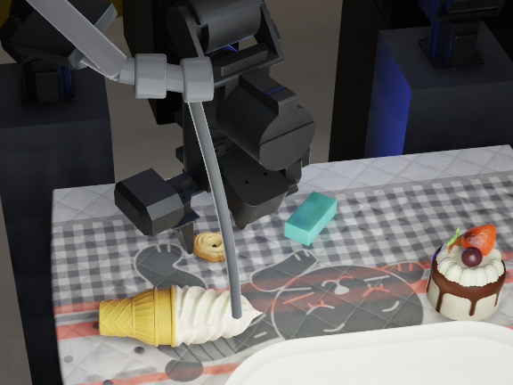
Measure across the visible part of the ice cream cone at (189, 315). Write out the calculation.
Physical span ≈ 14.0 cm
Edges: (99, 315), (257, 315)
Span in pixels = 257 - 99 = 158 px
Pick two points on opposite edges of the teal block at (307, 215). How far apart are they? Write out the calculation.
Physical span ≈ 3.3 cm
Edges: (298, 207), (323, 228)
Span in pixels = sqrt((323 - 298)^2 + (228 - 207)^2) = 33 px
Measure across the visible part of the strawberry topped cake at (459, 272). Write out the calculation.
Physical span ≈ 6.5 cm
Edges: (430, 272), (505, 272)
Span in pixels = 505 - 430 = 75 px
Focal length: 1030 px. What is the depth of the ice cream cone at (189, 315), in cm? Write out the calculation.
Distance = focal length * physical span / span in pixels = 1030 * 14.0 / 158 = 91.3 cm
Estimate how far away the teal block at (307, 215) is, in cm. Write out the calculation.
Distance = focal length * physical span / span in pixels = 1030 * 3.3 / 33 = 103.0 cm
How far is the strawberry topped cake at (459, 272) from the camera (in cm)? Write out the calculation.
Distance = focal length * physical span / span in pixels = 1030 * 6.5 / 75 = 89.3 cm
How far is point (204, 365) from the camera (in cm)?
90.1
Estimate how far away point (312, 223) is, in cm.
101.5
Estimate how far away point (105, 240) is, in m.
1.03
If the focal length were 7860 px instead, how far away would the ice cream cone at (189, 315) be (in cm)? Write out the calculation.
Distance = focal length * physical span / span in pixels = 7860 * 14.0 / 158 = 696.5 cm
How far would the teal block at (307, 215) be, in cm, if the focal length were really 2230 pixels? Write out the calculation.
Distance = focal length * physical span / span in pixels = 2230 * 3.3 / 33 = 223.0 cm
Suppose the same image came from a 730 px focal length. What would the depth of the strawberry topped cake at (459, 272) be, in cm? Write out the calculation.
Distance = focal length * physical span / span in pixels = 730 * 6.5 / 75 = 63.3 cm
